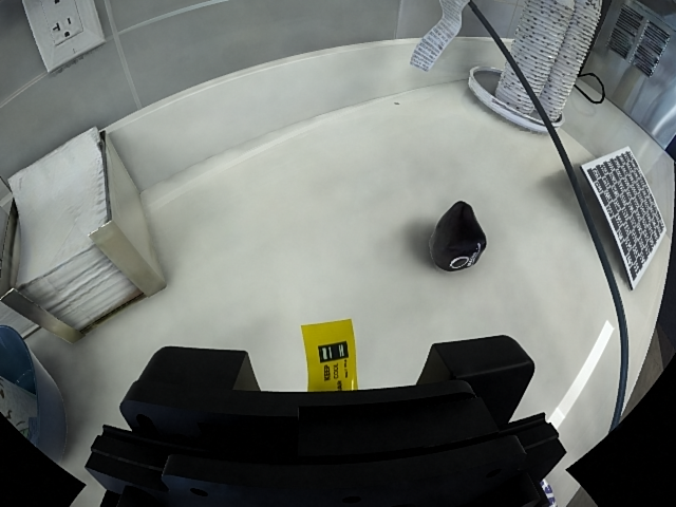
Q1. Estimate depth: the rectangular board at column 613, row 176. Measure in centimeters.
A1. 34.5cm

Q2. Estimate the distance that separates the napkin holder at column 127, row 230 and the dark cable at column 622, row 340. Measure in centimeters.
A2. 44.8cm

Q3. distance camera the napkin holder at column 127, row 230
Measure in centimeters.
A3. 21.3cm

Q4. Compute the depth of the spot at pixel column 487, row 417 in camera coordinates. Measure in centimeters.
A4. 3.7cm

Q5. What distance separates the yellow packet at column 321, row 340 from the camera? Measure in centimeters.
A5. 16.8cm

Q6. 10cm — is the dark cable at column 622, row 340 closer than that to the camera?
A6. No

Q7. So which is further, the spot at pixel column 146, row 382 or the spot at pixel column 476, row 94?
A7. The spot at pixel column 476, row 94

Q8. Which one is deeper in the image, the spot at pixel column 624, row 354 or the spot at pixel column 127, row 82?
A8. The spot at pixel column 127, row 82

